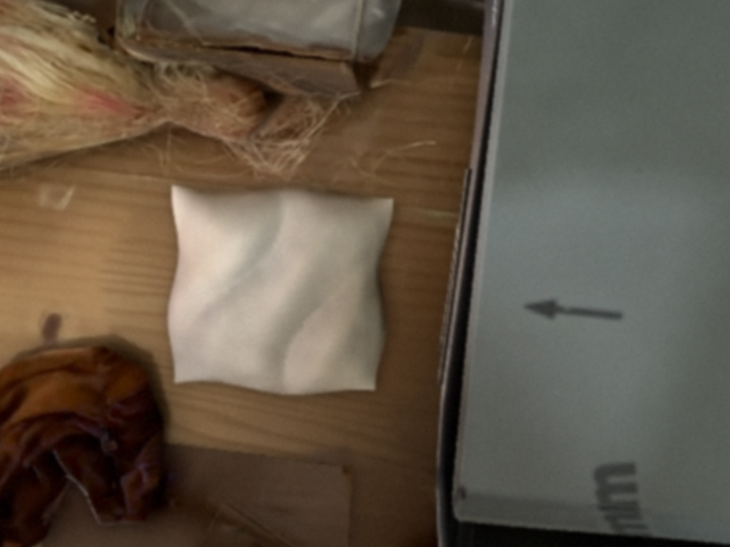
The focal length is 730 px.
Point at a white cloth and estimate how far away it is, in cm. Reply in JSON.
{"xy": [309, 315], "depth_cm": 47.9}
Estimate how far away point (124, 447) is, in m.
0.468
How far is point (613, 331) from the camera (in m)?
0.277
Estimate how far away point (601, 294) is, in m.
0.277
